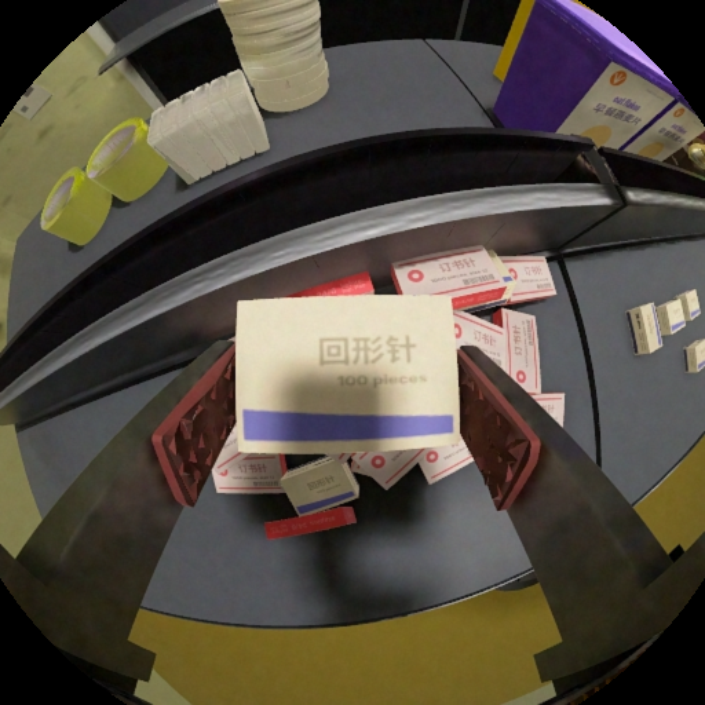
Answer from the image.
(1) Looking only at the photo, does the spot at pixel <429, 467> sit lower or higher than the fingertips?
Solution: Lower
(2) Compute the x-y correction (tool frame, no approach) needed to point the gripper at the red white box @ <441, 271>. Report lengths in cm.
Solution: right 6.0; up 1.6
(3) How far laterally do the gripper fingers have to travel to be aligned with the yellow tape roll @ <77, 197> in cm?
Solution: left 33.2
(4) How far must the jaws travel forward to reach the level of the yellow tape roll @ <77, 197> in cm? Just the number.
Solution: 19.6
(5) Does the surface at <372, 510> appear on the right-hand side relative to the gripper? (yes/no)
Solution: Yes
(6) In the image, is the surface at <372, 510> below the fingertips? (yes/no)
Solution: Yes
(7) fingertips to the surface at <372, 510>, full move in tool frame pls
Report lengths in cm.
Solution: right 2.1; down 18.3; forward 9.2
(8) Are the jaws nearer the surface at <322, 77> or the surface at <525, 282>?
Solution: surface at <525, 282>
